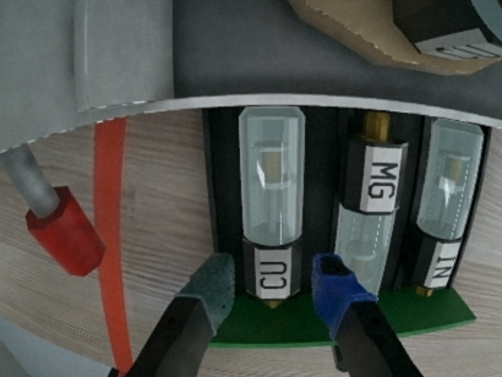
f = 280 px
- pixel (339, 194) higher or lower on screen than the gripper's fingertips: higher
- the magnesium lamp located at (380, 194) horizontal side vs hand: right
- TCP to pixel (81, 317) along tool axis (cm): 1
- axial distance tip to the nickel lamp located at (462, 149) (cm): 2
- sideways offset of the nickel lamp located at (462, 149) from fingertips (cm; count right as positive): 9
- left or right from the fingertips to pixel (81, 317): left
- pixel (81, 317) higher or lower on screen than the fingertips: lower
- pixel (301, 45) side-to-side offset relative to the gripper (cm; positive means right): 1
